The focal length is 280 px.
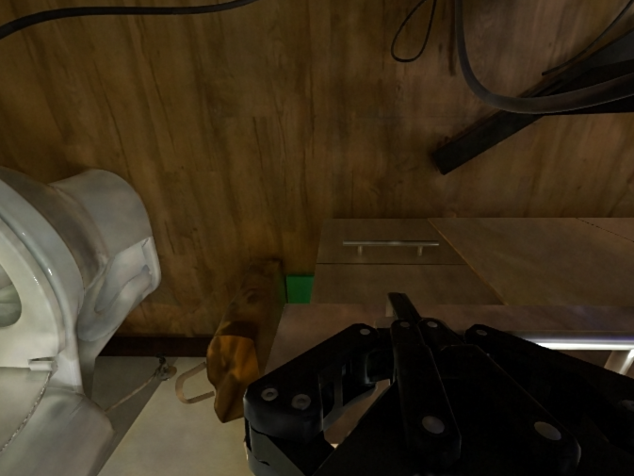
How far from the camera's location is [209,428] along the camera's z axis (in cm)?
80.2

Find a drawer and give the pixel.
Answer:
(389,242)

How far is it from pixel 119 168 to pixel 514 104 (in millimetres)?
1032

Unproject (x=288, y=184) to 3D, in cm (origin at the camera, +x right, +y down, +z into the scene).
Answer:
(-8.5, -16.5, 88.5)

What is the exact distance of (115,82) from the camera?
32.28 inches

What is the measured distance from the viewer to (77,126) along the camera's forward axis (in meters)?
0.874

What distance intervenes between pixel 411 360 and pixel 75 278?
2.555 feet

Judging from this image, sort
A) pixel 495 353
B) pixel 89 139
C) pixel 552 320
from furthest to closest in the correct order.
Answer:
pixel 89 139 > pixel 552 320 > pixel 495 353

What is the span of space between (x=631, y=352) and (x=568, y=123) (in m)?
0.894

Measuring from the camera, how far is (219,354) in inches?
28.47

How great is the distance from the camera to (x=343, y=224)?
30.22 inches

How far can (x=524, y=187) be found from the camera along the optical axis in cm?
82.9

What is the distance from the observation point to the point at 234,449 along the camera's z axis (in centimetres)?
74.4

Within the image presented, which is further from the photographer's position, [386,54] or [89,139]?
[89,139]

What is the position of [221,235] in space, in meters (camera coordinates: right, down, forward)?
(-0.319, -0.006, 0.969)

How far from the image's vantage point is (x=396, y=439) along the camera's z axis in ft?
0.214

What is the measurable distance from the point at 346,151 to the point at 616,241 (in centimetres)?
69.3

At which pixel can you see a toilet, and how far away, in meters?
(2, 343), 0.639 meters

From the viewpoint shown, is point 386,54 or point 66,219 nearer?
point 66,219
